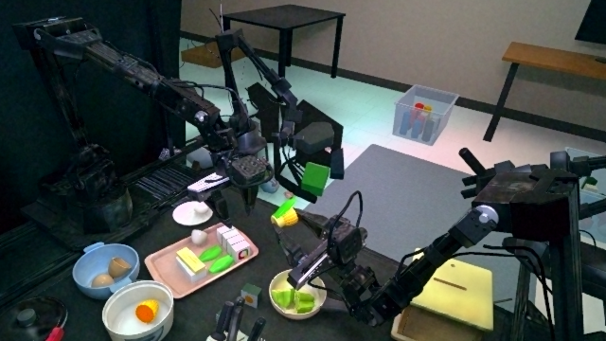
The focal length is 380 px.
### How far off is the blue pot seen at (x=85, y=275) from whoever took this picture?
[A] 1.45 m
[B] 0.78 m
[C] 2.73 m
[B] 0.78 m

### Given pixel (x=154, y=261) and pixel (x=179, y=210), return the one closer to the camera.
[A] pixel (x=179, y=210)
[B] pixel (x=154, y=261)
[B] pixel (x=154, y=261)

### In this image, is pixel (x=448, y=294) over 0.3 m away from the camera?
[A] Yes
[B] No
[A] Yes

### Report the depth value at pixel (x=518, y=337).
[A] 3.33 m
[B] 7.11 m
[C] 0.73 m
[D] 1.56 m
[C] 0.73 m

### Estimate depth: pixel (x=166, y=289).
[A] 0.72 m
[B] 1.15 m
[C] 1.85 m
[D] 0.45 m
[A] 0.72 m

